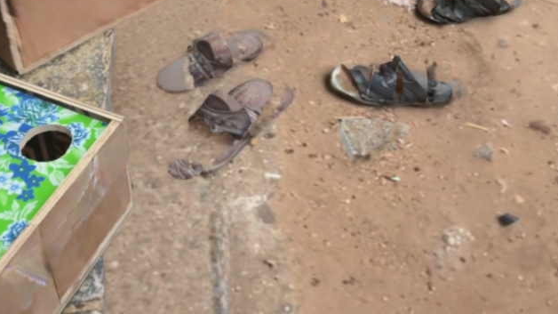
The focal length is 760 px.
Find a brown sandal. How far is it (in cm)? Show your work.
Location: (214, 51)
Edges: (198, 41), (217, 77)
Size in pixels = √((217 − 198)² + (77 − 41)²) = 41 px
Real size ≈ 9.1 cm
Depth = focal length × real size / size in pixels = 760 × 9.1 / 41 = 168.7 cm
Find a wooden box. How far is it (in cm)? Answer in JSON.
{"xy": [71, 215], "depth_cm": 89.9}
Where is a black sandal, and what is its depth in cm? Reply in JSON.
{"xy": [436, 89], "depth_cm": 178.0}
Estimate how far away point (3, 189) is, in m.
0.869
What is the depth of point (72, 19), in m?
1.273
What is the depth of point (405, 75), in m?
1.728
